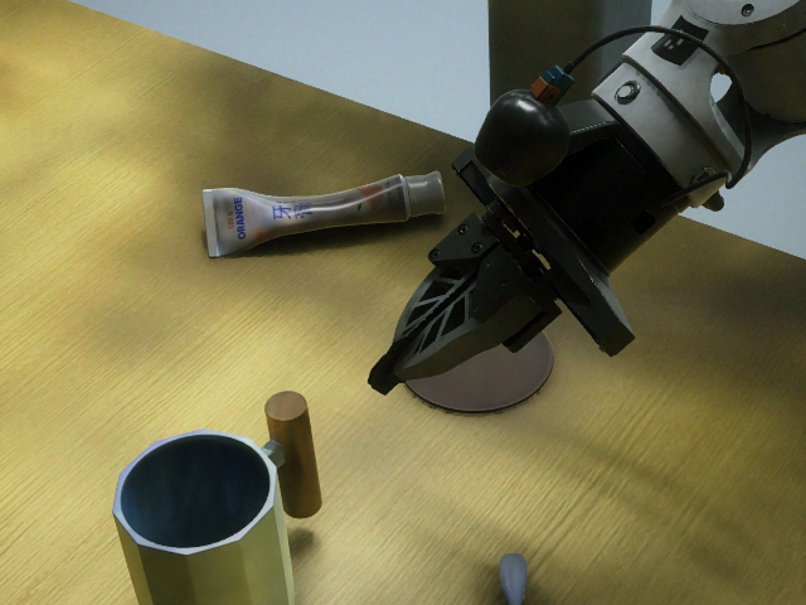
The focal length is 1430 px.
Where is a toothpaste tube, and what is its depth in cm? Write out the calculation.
Pixel: (373, 203)
Opposite edges: (205, 224), (409, 202)
Span in pixels = sqrt((409 - 205)^2 + (224 - 202)^2) = 205 px
Actual span: about 14.6 cm
Distance from the camera = focal length * actual span / span in pixels = 1430 * 14.6 / 205 = 101.8 cm
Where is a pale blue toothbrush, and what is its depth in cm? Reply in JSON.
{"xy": [515, 596], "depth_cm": 76.0}
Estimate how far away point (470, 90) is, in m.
2.52
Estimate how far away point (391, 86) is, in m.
2.54
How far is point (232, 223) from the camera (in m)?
1.02
